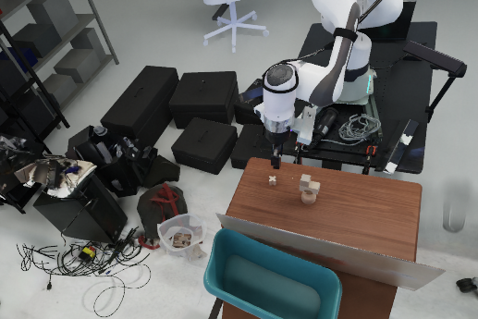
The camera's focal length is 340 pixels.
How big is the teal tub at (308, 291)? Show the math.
Actual size ≈ 40.8 cm
Edges: (208, 261), (338, 312)
Size in pixels = √((338 − 208)² + (312 − 261)²) = 140 px
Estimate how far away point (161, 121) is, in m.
2.692
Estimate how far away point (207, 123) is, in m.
2.453
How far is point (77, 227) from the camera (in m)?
2.148
